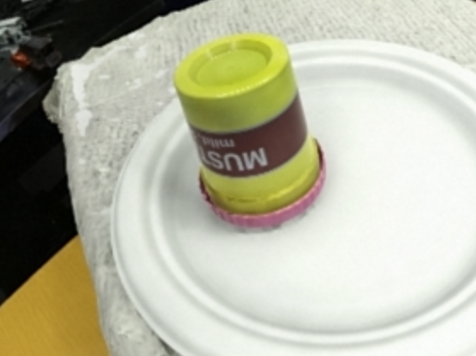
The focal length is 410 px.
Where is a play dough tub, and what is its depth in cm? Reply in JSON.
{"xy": [270, 172], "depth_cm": 13.4}
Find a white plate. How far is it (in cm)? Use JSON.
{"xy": [446, 147], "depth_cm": 15.9}
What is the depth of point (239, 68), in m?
0.122
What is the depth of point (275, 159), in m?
0.131
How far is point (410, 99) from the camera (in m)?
0.179
